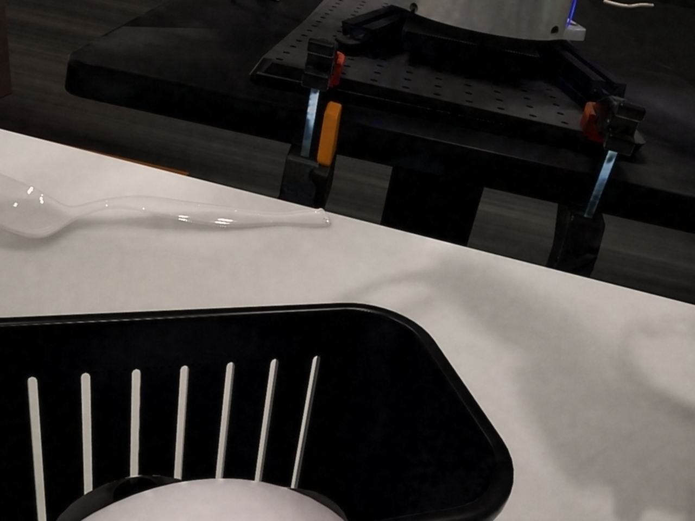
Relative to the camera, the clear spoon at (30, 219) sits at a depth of thirty-seven centimetres.
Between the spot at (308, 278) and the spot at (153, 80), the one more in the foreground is the spot at (308, 278).
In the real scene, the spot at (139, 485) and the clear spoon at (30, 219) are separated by twenty-five centimetres, point to point.
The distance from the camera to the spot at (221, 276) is thirty-six centimetres.
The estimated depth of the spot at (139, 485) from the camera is sixteen centimetres.
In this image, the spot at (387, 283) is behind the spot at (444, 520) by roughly twenty-seven centimetres.
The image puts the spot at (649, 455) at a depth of thirty centimetres.
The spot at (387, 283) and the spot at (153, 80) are twenty-five centimetres apart.
